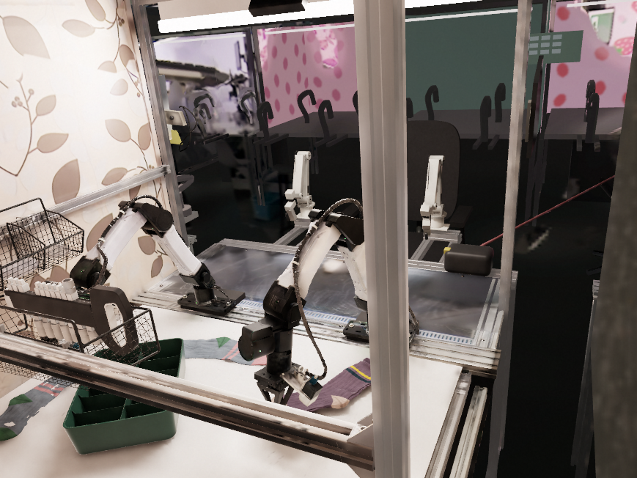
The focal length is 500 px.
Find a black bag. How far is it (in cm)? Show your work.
Location: (462, 262)
Edges: (444, 257), (493, 262)
Apparent span = sqrt((493 - 444)**2 + (262 - 257)**2) = 49 px
Physical span ~ 16.5 cm
Distance = focal length * physical span / apparent span = 500 * 16.5 / 49 = 168.4 cm
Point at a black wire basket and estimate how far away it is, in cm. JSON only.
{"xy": [34, 253], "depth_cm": 125.5}
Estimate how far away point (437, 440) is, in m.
1.09
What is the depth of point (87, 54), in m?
1.55
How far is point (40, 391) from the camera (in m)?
1.34
